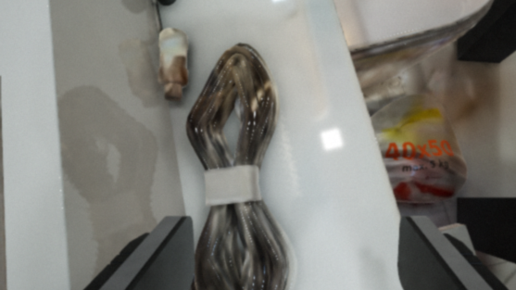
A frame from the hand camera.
[request] Are my finger tips less than 3 in off from the coiled cable @ <246, 82>?
(1) Yes
(2) No
[reply] 2
[request] Which is closest to the pincers, pixel <251, 89> or the small cylinder @ <174, 56>?
(1) pixel <251, 89>
(2) the small cylinder @ <174, 56>
[reply] 1
